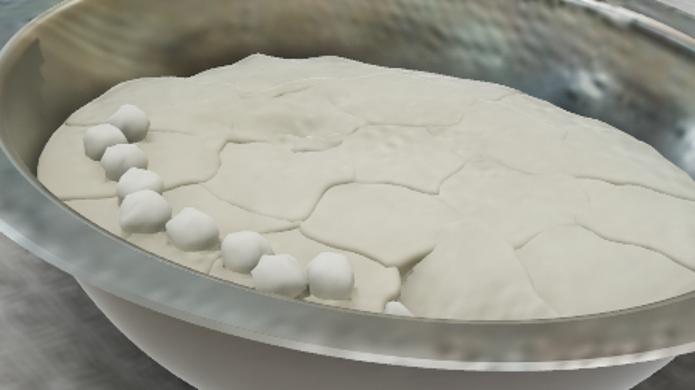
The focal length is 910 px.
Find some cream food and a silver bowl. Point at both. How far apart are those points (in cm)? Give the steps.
Cream food: pixel (427, 167), depth ≈ 14.5 cm
Silver bowl: pixel (342, 364), depth ≈ 10.2 cm
Offset in the image plane ≈ 3.0 cm
Depth offset = 14.5 - 10.2 = 4.3 cm
Distance = √(offset in the image plane² + depth offset²) = √(3.0² + 4.3²) = 5.2 cm
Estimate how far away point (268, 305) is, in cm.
9.4
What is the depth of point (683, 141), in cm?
16.6
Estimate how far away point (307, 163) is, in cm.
14.3
